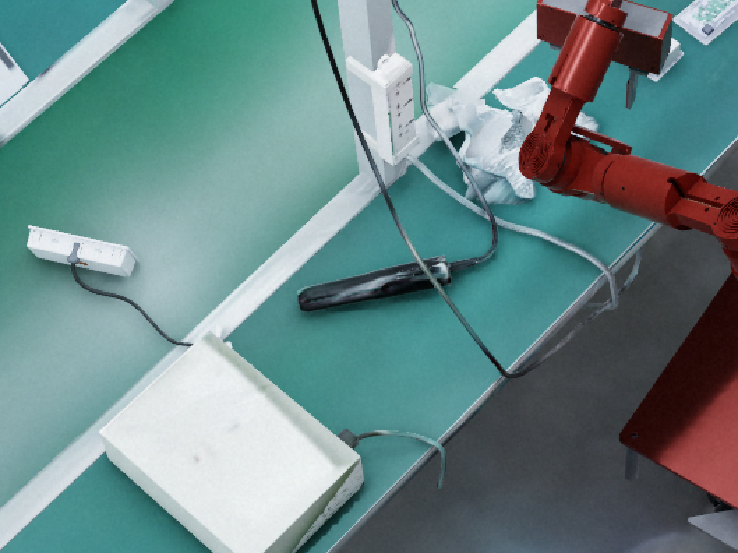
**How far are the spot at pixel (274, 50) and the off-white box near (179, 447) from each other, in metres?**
About 0.66 m, straight-line.

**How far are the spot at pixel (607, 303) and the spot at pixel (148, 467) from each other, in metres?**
About 0.64 m, straight-line.

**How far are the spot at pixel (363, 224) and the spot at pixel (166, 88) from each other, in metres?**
About 0.36 m, straight-line.

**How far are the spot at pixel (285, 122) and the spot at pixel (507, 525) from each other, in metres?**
About 0.86 m, straight-line.

